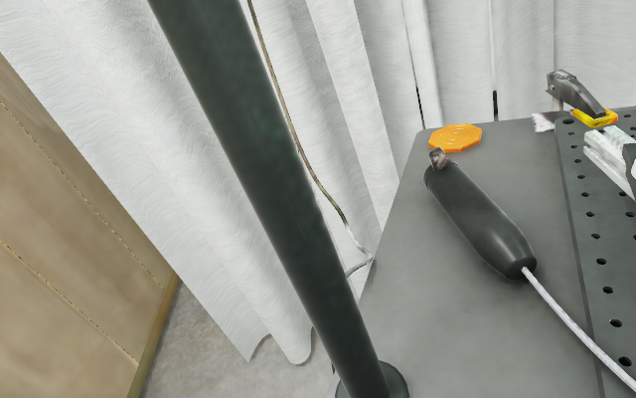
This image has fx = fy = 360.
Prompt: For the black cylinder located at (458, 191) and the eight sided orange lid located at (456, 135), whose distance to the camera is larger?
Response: the eight sided orange lid

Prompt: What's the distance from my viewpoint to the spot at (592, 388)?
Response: 8.5 inches

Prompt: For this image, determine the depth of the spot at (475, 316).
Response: 10.9 inches

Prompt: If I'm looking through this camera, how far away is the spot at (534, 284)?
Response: 10.2 inches

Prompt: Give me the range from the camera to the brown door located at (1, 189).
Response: 39.9 inches

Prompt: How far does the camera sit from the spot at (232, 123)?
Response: 5.0 inches

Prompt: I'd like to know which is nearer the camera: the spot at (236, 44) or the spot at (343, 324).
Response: the spot at (236, 44)

